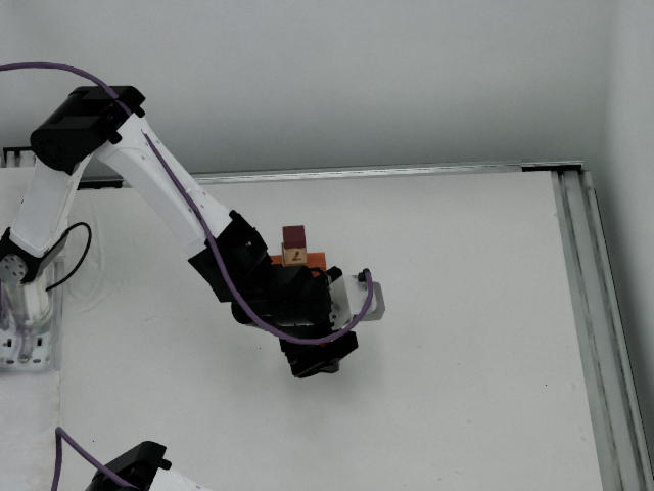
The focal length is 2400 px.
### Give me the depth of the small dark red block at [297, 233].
3.22 metres.

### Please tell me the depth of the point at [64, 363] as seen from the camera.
3.22 metres.

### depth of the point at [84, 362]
3.22 metres.

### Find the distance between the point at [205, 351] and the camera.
3.23 metres.

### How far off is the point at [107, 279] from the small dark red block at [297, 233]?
0.29 metres.

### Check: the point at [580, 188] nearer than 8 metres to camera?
Yes.

